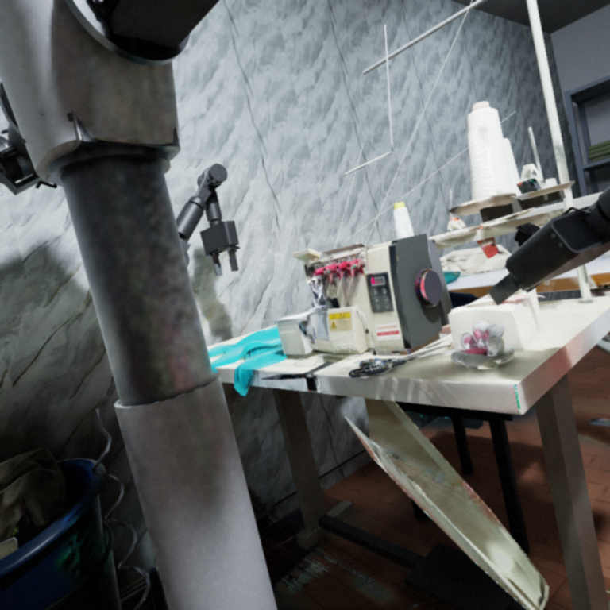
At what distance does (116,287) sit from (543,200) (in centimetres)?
78.4

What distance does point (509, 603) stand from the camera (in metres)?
1.033

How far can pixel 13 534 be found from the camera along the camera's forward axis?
102.9cm

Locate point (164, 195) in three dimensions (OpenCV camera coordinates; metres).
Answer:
(-0.231, -0.179, 0.698)

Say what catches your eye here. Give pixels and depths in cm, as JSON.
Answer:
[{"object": "white thread cone", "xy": [483, 125], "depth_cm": 71.4}, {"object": "thread stand", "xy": [530, 201], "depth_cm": 80.1}, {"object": "scrap chute", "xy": [415, 476], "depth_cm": 75.3}]

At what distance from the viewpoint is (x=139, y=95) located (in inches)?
24.69

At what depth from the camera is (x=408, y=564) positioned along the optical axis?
127.0 cm

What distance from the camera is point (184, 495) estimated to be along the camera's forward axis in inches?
26.19

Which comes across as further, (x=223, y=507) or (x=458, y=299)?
(x=458, y=299)

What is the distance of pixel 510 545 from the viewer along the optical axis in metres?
0.651

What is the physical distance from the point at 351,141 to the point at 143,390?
189.4 cm

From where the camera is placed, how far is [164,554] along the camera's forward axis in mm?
684

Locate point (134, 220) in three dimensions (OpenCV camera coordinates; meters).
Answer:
(-0.260, -0.129, 0.649)

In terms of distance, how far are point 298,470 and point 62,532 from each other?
0.786 metres

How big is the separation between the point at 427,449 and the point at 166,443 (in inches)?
18.02

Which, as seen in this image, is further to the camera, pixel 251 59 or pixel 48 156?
pixel 251 59

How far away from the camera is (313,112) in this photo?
2.072 m

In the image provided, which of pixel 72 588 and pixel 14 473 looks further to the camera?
pixel 14 473
